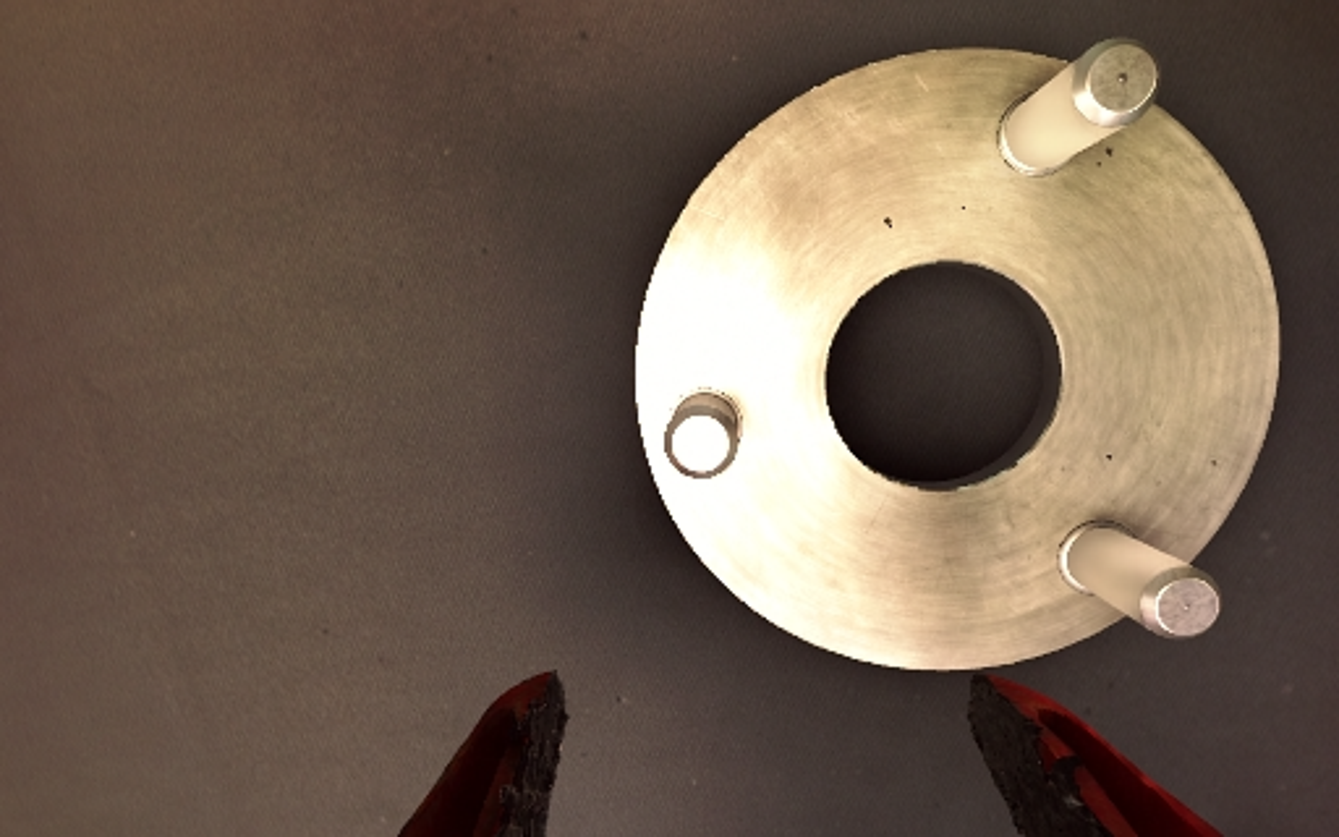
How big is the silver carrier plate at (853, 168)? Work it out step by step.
Actual size ≈ 13.7 cm
Edges: (635, 379), (1278, 338)
Apparent size = sqrt((1278 - 635)^2 + (379 - 338)^2) = 644 px
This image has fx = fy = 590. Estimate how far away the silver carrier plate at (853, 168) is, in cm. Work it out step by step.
Distance = focal length * actual size / apparent size = 590 * 13.7 / 644 = 12.6 cm
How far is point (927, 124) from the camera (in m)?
0.12
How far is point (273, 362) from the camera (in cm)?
15.2
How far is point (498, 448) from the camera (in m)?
0.15
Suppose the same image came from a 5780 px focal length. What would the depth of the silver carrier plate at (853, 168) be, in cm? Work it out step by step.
Distance = focal length * actual size / apparent size = 5780 * 13.7 / 644 = 123.0 cm
